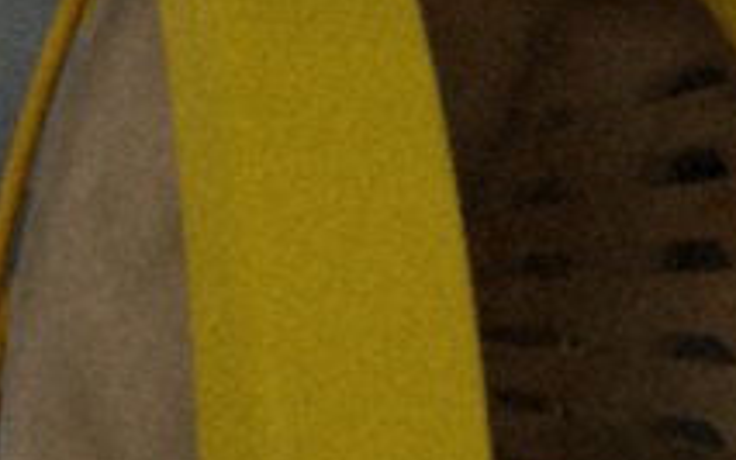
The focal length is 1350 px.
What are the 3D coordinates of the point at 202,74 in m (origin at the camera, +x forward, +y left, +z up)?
(0.108, 0.013, 0.012)

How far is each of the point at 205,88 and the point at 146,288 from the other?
0.091 feet

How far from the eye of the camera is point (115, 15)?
0.160m

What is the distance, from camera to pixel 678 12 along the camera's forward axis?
0.710 feet

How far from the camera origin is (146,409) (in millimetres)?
123

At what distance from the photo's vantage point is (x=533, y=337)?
31.6 centimetres

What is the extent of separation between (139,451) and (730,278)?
0.109m

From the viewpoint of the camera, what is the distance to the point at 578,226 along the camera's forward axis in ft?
0.816

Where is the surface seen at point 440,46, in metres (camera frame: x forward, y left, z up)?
(0.259, -0.014, 0.035)

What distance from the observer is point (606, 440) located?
0.238 m

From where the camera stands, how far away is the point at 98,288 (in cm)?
13.7

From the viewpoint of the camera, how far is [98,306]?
13.6 cm

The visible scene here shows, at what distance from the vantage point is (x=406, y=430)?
3.69 inches

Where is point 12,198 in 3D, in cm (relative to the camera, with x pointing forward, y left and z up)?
(16.7, 4.4, 0.4)

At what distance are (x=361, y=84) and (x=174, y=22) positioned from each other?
22 mm
